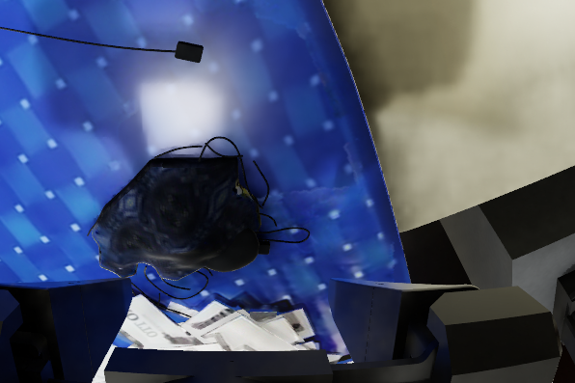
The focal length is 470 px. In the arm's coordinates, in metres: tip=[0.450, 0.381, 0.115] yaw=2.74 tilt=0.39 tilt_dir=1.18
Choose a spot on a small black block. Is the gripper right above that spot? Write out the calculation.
Small black block: at (184, 51)
Going straight down, the gripper lands at: (230, 240)
Error right in the image ≈ -0.018 m
Error up in the image ≈ 0.090 m
Image right, in the arm's axes = (cos(yaw), sin(yaw)) = (cos(2.74), sin(2.74)) = (-0.920, 0.391)
Image up, in the arm's axes = (-sin(yaw), cos(yaw)) = (-0.391, -0.920)
Move = error right · image right + error up · image up = -0.018 · (-0.920, 0.391) + 0.090 · (-0.391, -0.920) = (-0.019, -0.090) m
Target = tip + move = (0.450, 0.381) + (-0.019, -0.090) = (0.431, 0.291) m
Length of the move = √((-0.019)² + (-0.090)²) = 0.092 m
Lined up (within 0.02 m)? 0.092 ≥ 0.02, so no
